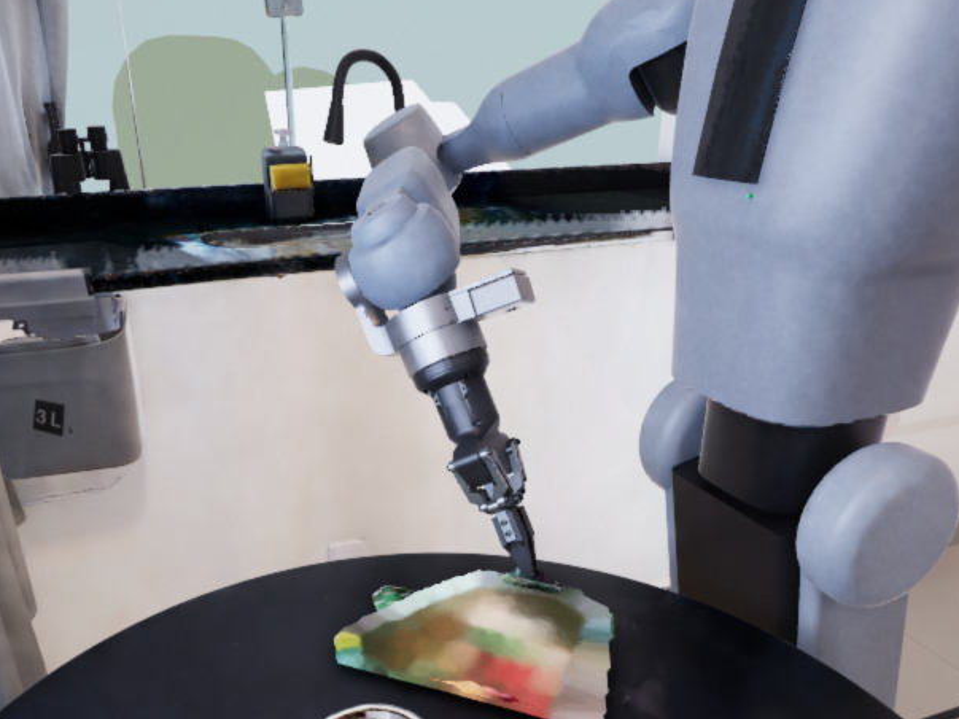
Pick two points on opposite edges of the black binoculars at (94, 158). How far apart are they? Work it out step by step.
Physical size ~ 15.9 cm
Opposite edges: (49, 161), (122, 157)
Size in the image = sqrt((122 - 49)**2 + (161 - 157)**2) = 73 px
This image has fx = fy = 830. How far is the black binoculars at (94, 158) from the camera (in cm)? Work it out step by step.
Depth = focal length * physical size / size in the image = 830 * 15.9 / 73 = 180.8 cm
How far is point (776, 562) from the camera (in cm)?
73.3
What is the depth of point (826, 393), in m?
0.652
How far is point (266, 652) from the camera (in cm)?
68.1
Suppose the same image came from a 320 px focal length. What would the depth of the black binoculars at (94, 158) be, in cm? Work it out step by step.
Depth = focal length * physical size / size in the image = 320 * 15.9 / 73 = 69.7 cm
